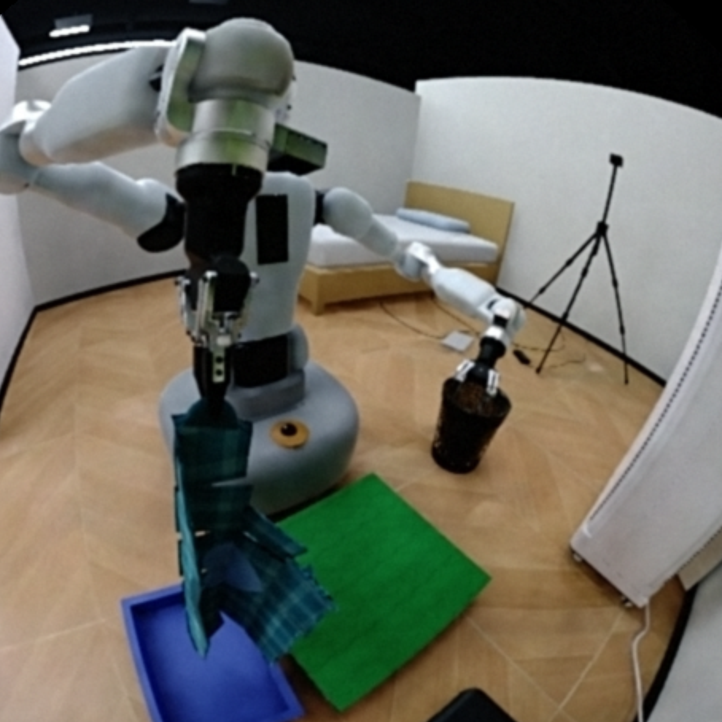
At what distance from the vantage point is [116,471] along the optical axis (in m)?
0.94

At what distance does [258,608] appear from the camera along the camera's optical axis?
416 millimetres

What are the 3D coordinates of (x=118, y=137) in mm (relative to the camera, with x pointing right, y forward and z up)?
(-212, 231, 214)

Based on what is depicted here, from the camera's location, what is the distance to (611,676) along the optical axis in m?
0.51

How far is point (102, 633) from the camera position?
19.52 inches

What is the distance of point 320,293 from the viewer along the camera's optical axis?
212.1 cm

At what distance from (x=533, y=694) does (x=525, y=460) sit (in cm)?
86.8

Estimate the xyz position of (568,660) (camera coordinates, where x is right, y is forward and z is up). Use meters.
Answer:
(0.553, 0.569, -0.728)

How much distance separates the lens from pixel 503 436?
1.37m

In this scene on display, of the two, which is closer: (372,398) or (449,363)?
(372,398)

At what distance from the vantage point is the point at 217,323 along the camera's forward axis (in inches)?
9.51

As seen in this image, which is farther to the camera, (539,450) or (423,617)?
(539,450)

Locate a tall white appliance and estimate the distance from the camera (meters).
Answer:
(681, 471), 0.570 meters

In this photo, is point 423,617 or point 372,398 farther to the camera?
point 372,398

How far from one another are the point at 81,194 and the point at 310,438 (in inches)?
27.77

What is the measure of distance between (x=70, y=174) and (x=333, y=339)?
160.4 centimetres

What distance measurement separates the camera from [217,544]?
36.1 cm

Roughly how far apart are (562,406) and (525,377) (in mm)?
277
